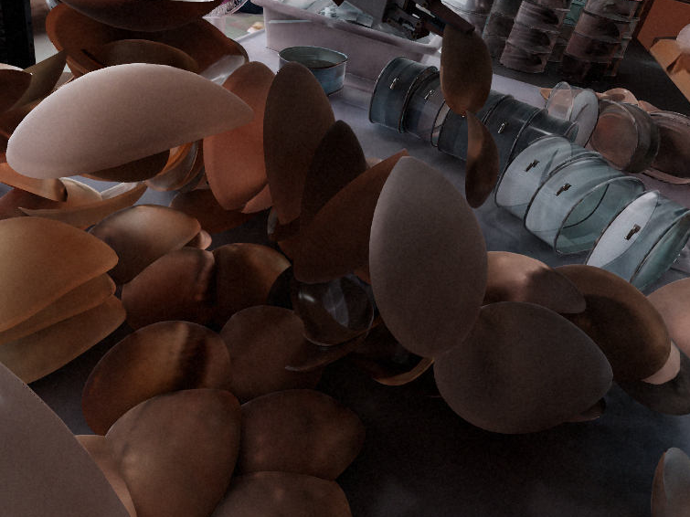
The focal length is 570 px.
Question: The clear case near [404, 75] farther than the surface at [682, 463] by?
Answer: ~20.8 inches

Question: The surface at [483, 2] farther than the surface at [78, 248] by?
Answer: ~43.4 inches

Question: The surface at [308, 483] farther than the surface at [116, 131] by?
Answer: ~4.4 inches

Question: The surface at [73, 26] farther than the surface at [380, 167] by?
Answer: ~4.2 inches

